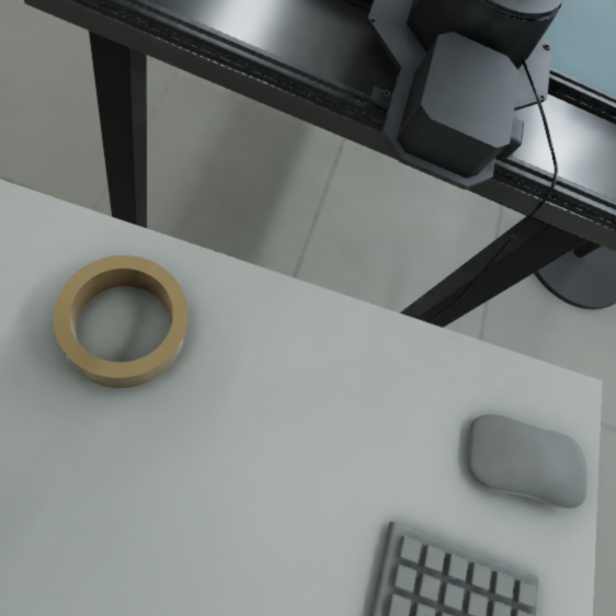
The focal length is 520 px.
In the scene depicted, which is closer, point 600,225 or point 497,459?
point 497,459

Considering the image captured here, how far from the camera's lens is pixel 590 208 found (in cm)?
54.6

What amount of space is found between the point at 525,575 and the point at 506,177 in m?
0.361

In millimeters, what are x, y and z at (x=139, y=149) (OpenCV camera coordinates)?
(-262, -248, 786)

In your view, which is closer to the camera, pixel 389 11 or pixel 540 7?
pixel 540 7

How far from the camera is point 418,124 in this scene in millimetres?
435

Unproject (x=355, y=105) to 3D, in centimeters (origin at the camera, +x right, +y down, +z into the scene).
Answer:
(4.6, -19.9, 50.3)

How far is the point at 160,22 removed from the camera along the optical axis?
47.3 cm

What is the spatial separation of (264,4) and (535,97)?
29.8 centimetres

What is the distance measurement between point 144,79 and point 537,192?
509mm

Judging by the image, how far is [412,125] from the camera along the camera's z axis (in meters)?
0.440

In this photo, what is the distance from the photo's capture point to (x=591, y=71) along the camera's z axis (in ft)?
2.131

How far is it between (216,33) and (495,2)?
0.838 feet

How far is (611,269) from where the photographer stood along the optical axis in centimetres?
153.6

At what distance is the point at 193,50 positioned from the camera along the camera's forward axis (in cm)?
49.3

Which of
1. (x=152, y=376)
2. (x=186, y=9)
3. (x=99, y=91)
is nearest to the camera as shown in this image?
(x=152, y=376)

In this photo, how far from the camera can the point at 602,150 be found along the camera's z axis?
0.606 meters
